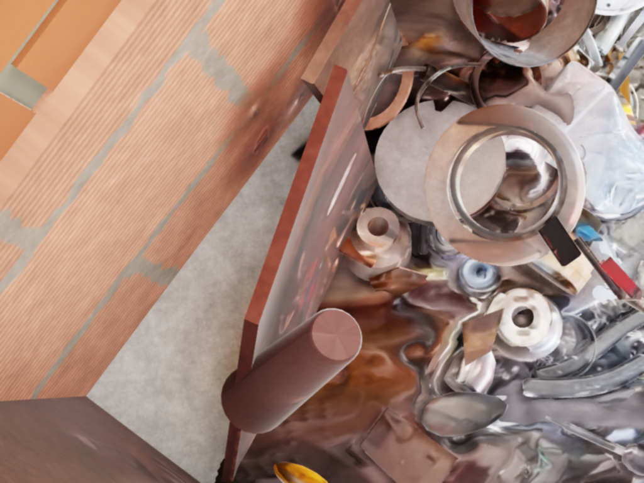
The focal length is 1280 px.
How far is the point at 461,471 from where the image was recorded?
3.323 feet

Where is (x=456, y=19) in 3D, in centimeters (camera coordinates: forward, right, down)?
(103.7, 10.9, -18.0)

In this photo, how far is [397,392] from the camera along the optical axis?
102.0 centimetres

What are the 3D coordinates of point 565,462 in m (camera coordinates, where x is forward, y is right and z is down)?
(1.019, 0.194, 0.176)

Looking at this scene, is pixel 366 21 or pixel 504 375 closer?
pixel 366 21

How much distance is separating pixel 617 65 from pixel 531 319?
0.221 metres

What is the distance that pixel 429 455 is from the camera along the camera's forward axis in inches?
40.19

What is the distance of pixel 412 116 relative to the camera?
1.045 meters

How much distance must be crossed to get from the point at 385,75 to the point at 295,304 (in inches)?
7.48

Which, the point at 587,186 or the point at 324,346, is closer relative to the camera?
the point at 324,346

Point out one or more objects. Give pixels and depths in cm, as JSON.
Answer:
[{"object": "wide thin-walled ring", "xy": [558, 30], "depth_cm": 103.6}, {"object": "curved grey bar", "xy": [621, 374], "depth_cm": 103.1}]

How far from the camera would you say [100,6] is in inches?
26.77

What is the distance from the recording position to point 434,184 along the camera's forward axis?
886 millimetres

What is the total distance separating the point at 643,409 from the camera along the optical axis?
3.326ft

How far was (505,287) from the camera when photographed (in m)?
1.050

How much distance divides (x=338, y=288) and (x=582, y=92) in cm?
25.7

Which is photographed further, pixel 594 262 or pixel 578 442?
pixel 578 442

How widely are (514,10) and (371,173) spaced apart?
7.32 inches
